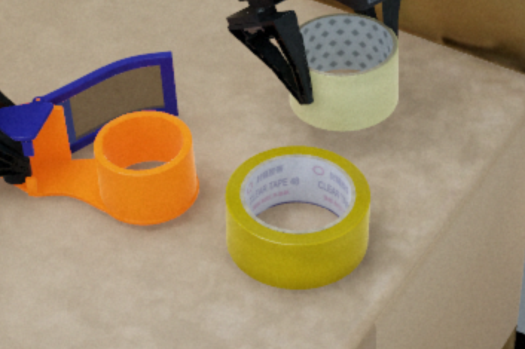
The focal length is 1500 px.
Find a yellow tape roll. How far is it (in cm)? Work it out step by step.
Pixel: (250, 195)
Edges: (226, 217), (368, 217)
Size in the image = 368 - 226 = 142 px
Actual size: about 10.0 cm
Depth = focal length * actual size / size in the image = 1500 * 10.0 / 142 = 105.6 cm
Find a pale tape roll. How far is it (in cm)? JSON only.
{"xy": [375, 80], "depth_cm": 112.0}
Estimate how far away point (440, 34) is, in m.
1.285
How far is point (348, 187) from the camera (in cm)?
107.3
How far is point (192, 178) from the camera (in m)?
1.099
